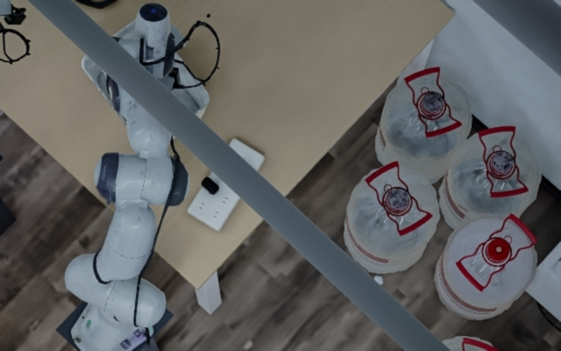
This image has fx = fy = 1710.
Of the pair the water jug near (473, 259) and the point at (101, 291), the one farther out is the water jug near (473, 259).
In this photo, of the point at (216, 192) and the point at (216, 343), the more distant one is the point at (216, 343).
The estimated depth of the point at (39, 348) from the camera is 5.19 metres.
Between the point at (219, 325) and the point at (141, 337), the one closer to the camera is the point at (141, 337).
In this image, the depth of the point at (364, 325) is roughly 5.22 metres.
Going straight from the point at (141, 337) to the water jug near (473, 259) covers 1.00 metres.
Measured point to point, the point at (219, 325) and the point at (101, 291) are 1.20 metres apart.
